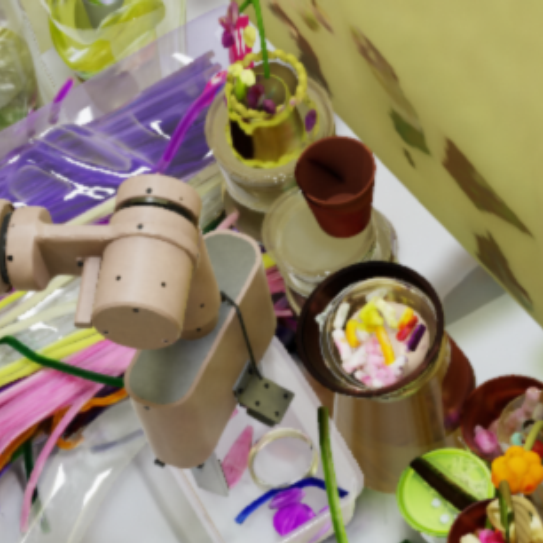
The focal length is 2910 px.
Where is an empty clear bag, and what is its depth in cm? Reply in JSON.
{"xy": [55, 506], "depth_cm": 221.8}
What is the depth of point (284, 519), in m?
2.182
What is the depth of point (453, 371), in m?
2.125
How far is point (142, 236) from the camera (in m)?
1.893
